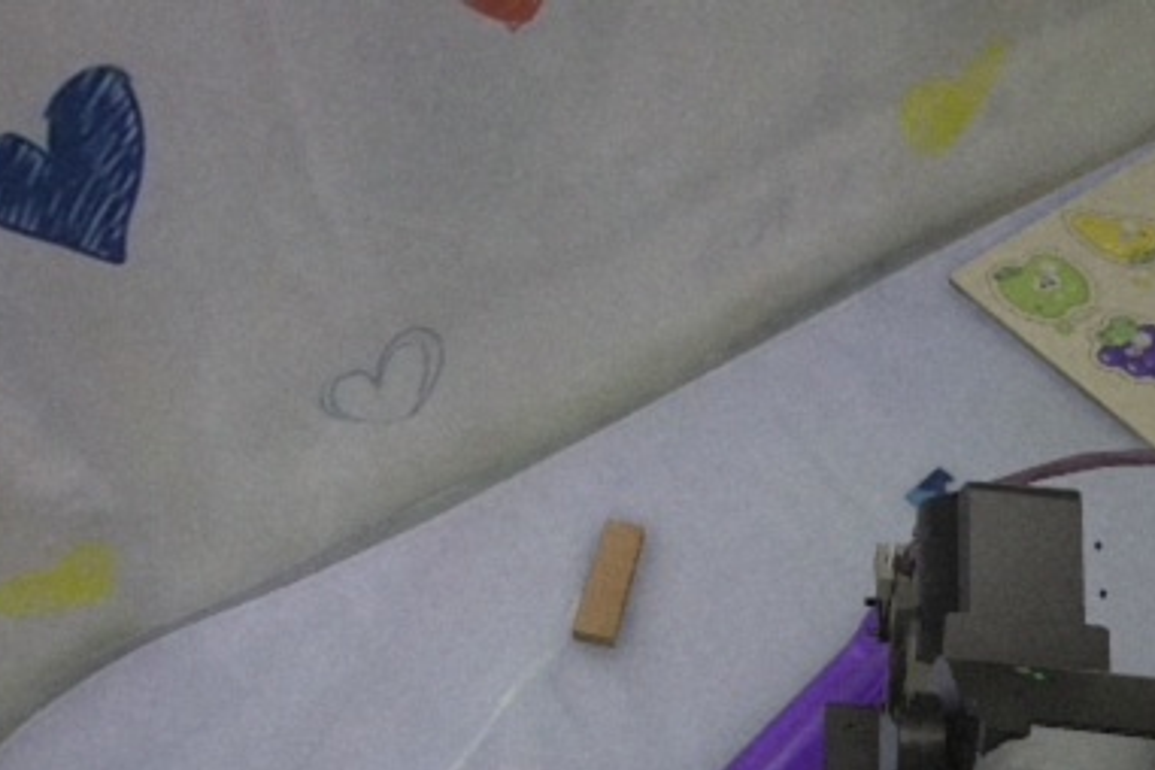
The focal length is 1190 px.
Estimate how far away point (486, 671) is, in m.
0.69
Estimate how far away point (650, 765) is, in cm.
64.2
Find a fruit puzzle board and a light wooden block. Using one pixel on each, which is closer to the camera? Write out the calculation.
Fruit puzzle board: at (1135, 192), depth ≈ 79.7 cm
Light wooden block: at (607, 607), depth ≈ 68.0 cm
Depths: 68.0 < 79.7
Closer to the camera: light wooden block
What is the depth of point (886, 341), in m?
0.77
